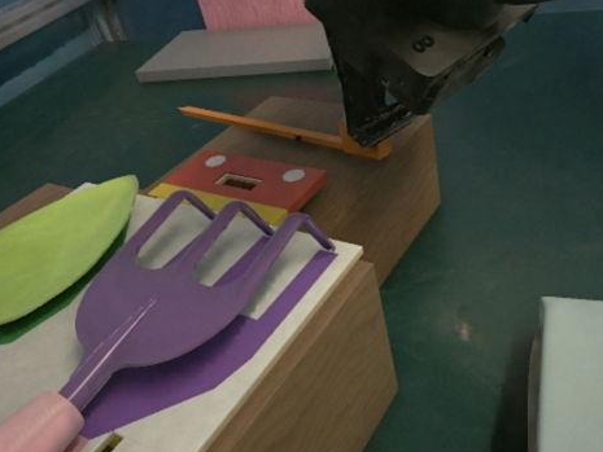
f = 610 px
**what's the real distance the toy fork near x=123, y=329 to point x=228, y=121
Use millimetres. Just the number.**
232

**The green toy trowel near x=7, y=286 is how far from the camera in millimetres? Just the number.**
287

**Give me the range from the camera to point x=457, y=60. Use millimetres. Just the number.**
233

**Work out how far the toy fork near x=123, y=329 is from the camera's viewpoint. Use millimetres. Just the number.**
220

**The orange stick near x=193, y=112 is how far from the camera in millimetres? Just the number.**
451

